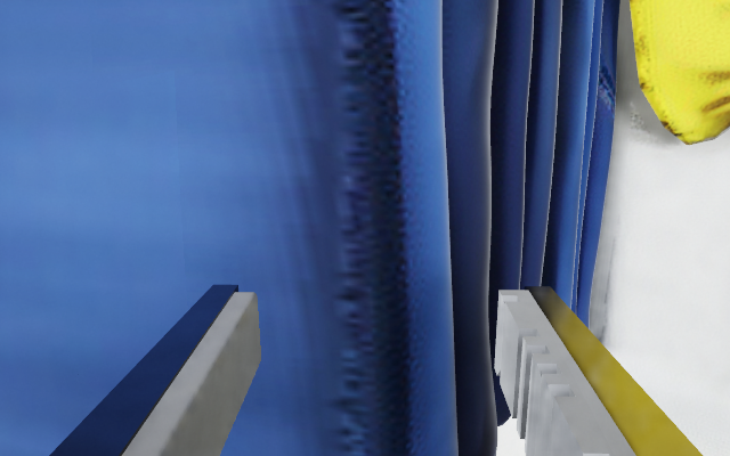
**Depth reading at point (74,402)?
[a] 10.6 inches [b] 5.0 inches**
b

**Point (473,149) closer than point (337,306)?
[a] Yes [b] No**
b

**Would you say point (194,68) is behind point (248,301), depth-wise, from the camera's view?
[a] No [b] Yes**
b

